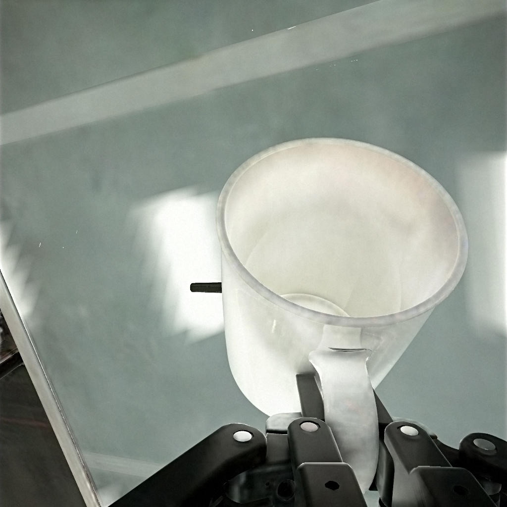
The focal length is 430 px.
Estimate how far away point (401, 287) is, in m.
0.20
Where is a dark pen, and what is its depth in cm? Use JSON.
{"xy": [212, 288], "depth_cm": 35.1}
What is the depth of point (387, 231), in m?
0.20
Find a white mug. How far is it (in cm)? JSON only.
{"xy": [370, 282], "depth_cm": 22.3}
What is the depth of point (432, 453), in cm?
10.7
